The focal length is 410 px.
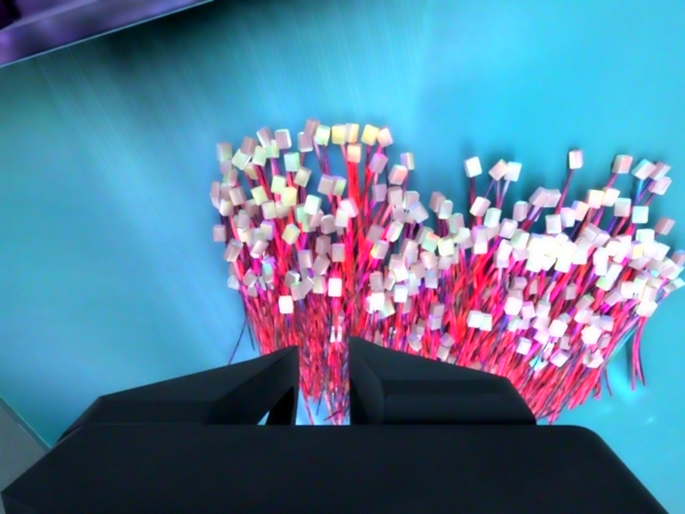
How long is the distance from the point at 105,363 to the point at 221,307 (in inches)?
2.64

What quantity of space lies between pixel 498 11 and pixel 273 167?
0.083 m

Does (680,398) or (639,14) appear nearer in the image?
(639,14)

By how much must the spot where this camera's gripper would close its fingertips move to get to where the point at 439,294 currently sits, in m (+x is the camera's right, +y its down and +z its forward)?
(0.043, -0.019, 0.022)

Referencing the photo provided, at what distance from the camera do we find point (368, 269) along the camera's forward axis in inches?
5.77

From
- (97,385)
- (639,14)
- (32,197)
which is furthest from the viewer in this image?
(97,385)

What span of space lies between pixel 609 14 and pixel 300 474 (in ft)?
0.486

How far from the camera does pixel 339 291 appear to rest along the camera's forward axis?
0.144m

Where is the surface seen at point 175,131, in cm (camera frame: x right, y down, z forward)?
(-5.6, -4.2, 13.7)

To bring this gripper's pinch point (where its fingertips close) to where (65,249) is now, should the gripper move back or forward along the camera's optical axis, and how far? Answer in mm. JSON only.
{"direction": "forward", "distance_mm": 28}

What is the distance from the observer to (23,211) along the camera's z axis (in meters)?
0.151

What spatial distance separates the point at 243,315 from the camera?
17.6cm

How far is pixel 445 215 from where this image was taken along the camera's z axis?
0.452 ft

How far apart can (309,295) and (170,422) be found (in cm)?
9.8

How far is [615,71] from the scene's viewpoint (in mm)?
128

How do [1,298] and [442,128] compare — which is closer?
[442,128]

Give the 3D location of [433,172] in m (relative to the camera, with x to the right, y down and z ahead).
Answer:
(0.033, -0.030, 0.145)

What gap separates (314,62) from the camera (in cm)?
12.6

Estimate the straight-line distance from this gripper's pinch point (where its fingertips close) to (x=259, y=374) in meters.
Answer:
0.056

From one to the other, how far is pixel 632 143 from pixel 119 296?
0.669 ft

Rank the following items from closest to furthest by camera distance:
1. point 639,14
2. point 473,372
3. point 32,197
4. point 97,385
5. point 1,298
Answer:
point 473,372 → point 639,14 → point 32,197 → point 1,298 → point 97,385

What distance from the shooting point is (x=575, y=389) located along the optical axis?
191 millimetres

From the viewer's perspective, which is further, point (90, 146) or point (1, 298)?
point (1, 298)

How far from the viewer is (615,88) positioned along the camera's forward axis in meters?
0.131

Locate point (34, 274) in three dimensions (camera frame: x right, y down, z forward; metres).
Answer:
(-0.125, 0.007, 0.165)

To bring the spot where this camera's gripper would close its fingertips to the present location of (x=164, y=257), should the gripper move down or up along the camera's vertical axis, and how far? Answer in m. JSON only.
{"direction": "up", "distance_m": 0.033}

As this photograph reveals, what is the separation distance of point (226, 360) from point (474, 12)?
167mm
